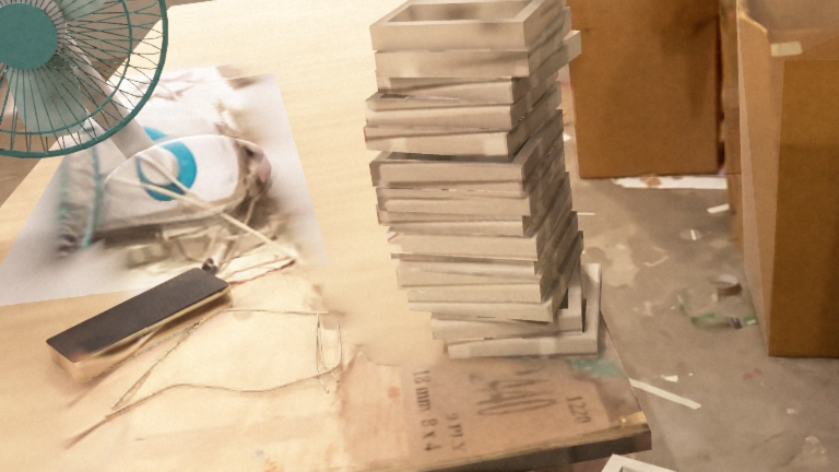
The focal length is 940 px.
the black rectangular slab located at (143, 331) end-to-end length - 16.4 centimetres
